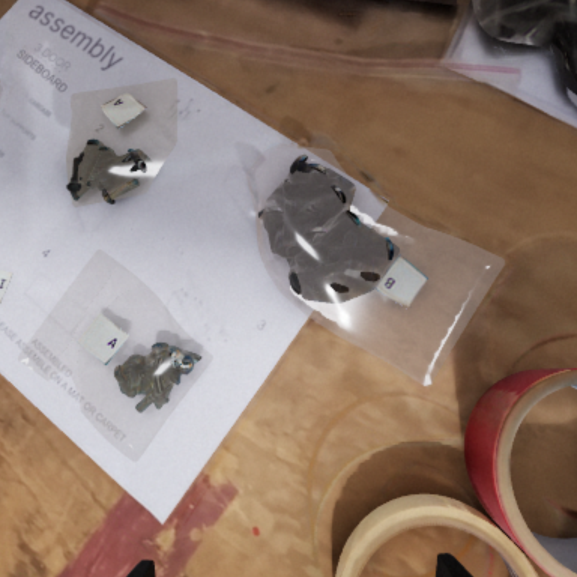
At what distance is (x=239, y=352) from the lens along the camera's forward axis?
10.66 inches

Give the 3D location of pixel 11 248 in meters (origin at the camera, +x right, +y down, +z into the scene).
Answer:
(-0.173, -0.026, 0.295)

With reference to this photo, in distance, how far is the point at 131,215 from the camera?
0.290 m

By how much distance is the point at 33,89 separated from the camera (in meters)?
0.312

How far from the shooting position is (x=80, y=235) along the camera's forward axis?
0.957 ft

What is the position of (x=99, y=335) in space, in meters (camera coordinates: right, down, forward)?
(-0.108, 0.025, 0.275)

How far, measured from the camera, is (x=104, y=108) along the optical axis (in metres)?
0.298

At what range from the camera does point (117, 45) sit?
0.311m

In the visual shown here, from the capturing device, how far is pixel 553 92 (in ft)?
0.899

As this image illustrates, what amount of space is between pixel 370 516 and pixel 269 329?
106mm

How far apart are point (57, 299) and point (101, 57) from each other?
0.165 m

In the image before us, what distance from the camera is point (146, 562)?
11.6 centimetres

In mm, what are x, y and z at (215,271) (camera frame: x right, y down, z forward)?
(-43, -12, 280)

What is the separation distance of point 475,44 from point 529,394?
0.685 ft

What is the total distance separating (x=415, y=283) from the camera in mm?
259
